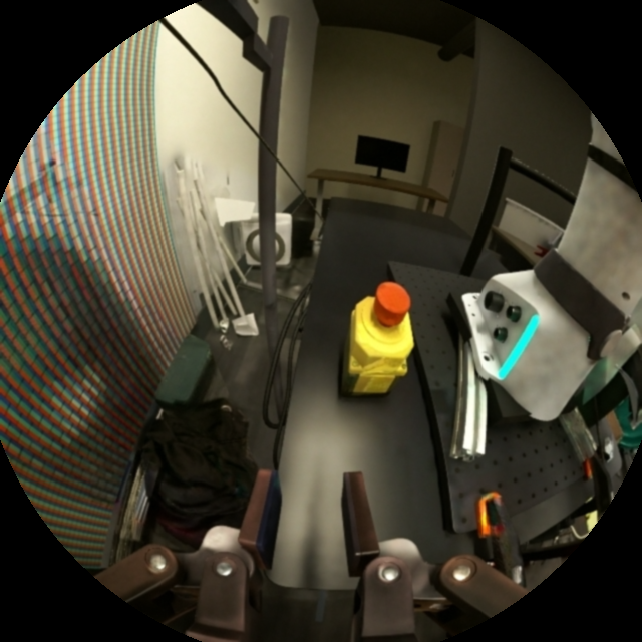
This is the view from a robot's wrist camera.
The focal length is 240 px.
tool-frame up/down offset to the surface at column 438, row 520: Down: 126 millimeters
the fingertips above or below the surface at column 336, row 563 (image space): Above
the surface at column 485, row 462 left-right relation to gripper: Right
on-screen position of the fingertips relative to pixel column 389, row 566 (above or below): Above
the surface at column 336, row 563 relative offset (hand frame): Right: 16 millimeters, down: 132 millimeters, forward: 13 millimeters
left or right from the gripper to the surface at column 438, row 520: Right
